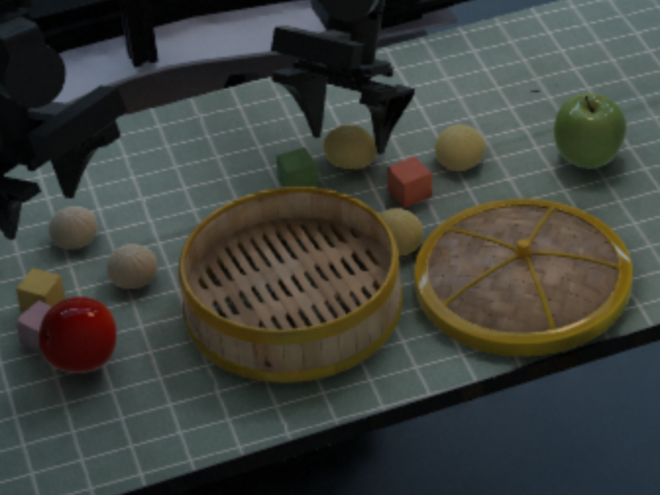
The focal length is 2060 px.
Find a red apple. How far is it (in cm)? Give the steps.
Location: (71, 340)
Edge pixels: (77, 296), (77, 373)
Size in the image = 373 - 296 = 77 px
Actual size ≈ 7.3 cm
Depth = focal length * actual size / size in the image = 2060 * 7.3 / 77 = 195.3 cm
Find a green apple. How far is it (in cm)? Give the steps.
Location: (590, 128)
Edge pixels: (590, 92), (590, 168)
Size in the image = 168 - 92 = 76 px
Actual size ≈ 8.3 cm
Depth = focal length * actual size / size in the image = 2060 * 8.3 / 76 = 225.0 cm
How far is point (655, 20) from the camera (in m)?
2.435
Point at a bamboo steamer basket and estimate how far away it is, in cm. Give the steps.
Location: (352, 232)
Edge pixels: (183, 296), (398, 272)
Size in the image = sqrt((398 - 183)^2 + (296 - 272)^2) = 216 px
Actual size ≈ 21.0 cm
Depth = focal length * actual size / size in the image = 2060 * 21.0 / 216 = 200.3 cm
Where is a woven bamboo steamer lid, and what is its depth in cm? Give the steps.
Location: (517, 272)
Edge pixels: (414, 276), (632, 276)
Size in the image = 632 - 414 = 218 px
Actual size ≈ 21.8 cm
Depth = focal length * actual size / size in the image = 2060 * 21.8 / 218 = 206.0 cm
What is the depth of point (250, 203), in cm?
211.2
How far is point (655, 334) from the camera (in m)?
2.060
